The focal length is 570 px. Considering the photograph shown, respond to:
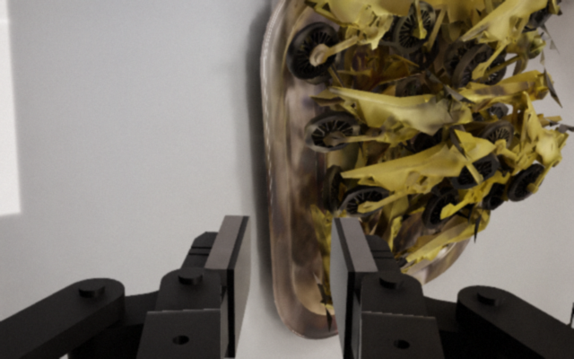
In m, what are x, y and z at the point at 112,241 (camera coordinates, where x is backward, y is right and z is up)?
(-0.344, -0.105, -0.037)

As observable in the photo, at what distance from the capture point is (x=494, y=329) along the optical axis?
0.333 ft

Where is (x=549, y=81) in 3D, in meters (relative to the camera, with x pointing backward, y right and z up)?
(-0.403, 0.185, 0.069)

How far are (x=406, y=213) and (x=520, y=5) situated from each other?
18.0cm

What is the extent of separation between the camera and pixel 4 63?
0.29 m

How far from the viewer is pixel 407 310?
4.17 inches

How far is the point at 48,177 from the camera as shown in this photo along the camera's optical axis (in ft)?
1.03

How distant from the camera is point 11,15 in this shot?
28.6cm

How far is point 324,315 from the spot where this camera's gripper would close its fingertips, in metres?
0.31

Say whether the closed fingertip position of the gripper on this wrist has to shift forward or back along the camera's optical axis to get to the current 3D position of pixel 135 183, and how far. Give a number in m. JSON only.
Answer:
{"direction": "forward", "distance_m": 0.190}

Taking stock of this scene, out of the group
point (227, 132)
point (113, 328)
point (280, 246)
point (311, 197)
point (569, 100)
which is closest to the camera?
point (113, 328)

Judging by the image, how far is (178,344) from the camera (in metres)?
0.09

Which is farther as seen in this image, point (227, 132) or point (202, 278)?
point (227, 132)

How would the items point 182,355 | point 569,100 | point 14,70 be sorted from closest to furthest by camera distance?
point 182,355, point 14,70, point 569,100

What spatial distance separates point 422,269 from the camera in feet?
1.70

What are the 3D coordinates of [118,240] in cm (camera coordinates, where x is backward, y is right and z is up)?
(-34.6, -10.2, -3.7)

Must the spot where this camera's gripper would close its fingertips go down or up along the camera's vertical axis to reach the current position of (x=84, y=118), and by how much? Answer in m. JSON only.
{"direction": "up", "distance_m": 0.055}

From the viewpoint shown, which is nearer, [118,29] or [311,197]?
[118,29]

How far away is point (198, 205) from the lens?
0.38 metres

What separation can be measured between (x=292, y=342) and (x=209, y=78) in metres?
0.22

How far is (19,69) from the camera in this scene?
0.29 m

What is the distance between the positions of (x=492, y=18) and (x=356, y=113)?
0.392ft

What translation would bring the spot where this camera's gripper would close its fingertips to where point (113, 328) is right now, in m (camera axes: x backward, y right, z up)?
(0.048, -0.034, -0.007)

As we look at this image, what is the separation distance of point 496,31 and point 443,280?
0.885 ft

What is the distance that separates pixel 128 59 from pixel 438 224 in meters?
0.27

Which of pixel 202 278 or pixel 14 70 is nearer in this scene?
pixel 202 278

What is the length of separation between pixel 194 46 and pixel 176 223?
0.367 feet
